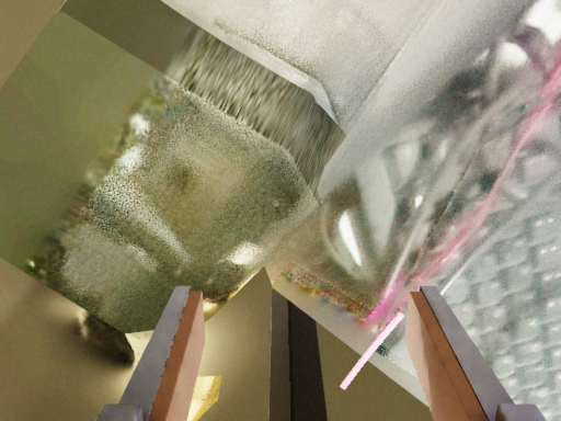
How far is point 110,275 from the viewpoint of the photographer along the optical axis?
0.335 meters

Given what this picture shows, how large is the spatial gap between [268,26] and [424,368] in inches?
10.14

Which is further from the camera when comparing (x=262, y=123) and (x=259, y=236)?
(x=259, y=236)

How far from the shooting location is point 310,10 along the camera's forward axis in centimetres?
31.7

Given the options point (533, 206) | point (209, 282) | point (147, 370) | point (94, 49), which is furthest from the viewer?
point (209, 282)

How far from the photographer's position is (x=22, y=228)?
32.3cm

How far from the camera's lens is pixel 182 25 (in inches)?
12.37

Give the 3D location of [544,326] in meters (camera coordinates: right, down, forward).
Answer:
(0.170, 0.075, 0.334)

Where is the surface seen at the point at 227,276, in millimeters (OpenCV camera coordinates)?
(-34, 43, 334)

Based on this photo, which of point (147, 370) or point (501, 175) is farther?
point (501, 175)

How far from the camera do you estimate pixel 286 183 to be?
31.0 centimetres

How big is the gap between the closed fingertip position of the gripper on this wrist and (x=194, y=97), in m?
0.192

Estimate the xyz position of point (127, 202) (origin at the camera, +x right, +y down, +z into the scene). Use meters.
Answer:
(-0.093, -0.005, 0.316)

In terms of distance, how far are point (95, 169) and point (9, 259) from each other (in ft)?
0.288

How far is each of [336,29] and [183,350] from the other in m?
0.264

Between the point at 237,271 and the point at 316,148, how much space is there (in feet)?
0.306

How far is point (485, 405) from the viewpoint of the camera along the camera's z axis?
8.9 centimetres

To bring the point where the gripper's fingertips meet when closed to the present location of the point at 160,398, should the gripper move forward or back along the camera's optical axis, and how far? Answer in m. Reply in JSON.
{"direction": "back", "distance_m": 0.039}

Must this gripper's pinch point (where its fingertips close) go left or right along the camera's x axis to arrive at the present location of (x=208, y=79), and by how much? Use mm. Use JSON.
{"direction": "left", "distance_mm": 48}

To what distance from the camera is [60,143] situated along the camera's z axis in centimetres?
30.3

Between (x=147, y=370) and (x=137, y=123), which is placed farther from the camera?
(x=137, y=123)

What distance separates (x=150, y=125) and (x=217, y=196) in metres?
0.057

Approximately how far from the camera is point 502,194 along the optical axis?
11.95 inches

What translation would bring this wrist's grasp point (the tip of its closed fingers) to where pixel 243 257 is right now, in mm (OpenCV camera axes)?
(-30, 3, 198)

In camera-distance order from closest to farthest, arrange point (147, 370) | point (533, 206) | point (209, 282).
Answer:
point (147, 370), point (533, 206), point (209, 282)

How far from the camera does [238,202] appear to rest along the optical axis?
315 mm

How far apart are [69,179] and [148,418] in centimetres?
25.3
